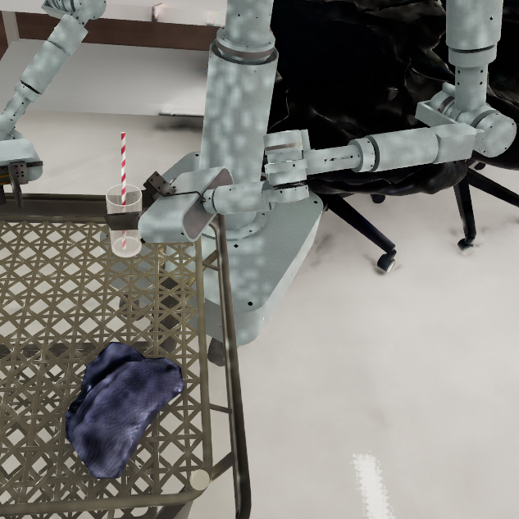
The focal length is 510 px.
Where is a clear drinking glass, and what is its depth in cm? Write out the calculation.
Position in the image: (130, 197)
Endpoints: (105, 199), (141, 196)
Size in the image = sqrt((141 - 105)**2 + (199 - 196)**2) = 36 px
True size ~ 6.1 cm
Depth = focal length * true size / size in the image = 510 * 6.1 / 36 = 86.4 cm
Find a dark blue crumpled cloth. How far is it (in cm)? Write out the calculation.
Position in the image: (111, 398)
Endpoints: (78, 455), (149, 358)
Size in the image = sqrt((149 - 78)**2 + (455 - 358)**2) = 120 px
True size ~ 15.6 cm
Depth = focal length * true size / size in the image = 510 * 15.6 / 120 = 66.3 cm
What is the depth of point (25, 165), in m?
0.839
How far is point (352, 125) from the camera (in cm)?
188.3
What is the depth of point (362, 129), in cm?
189.9
